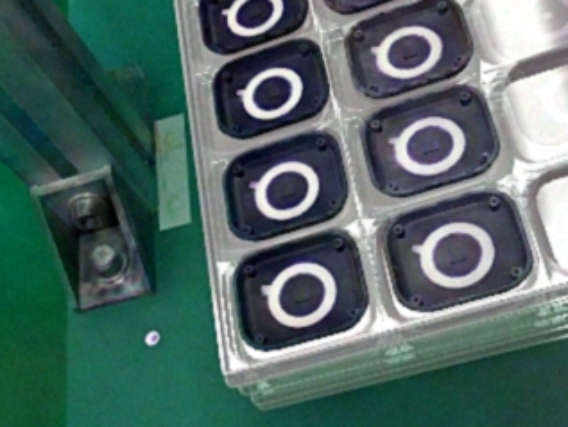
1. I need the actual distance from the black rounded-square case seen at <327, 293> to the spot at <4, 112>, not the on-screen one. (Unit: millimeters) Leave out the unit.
135
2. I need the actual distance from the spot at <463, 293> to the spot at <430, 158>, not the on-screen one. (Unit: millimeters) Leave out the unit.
52
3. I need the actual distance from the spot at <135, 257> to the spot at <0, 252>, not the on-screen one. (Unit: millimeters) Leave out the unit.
86
